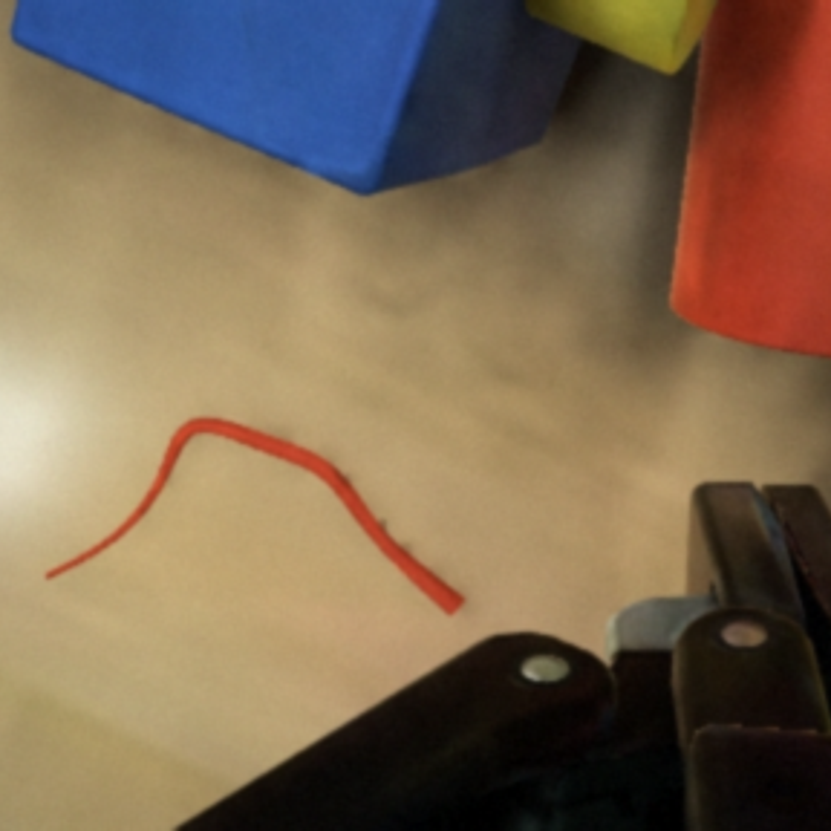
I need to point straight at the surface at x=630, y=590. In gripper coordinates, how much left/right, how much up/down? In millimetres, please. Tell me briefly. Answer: Move 10 millimetres to the left and 26 millimetres down.
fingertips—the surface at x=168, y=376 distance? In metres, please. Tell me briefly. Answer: The surface at x=168, y=376 lies roughly 0.093 metres from the fingertips.
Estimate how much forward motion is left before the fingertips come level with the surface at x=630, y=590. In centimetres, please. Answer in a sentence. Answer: In the gripper's forward direction, the gap from the tips to the surface at x=630, y=590 measures 4.1 centimetres.
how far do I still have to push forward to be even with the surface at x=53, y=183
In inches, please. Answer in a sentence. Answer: The forward distance from the fingertips along the gripper's axis to the surface at x=53, y=183 is 1.8 inches.
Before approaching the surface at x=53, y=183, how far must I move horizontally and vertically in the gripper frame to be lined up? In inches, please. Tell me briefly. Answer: Go 3.8 inches to the left and 1.5 inches up.
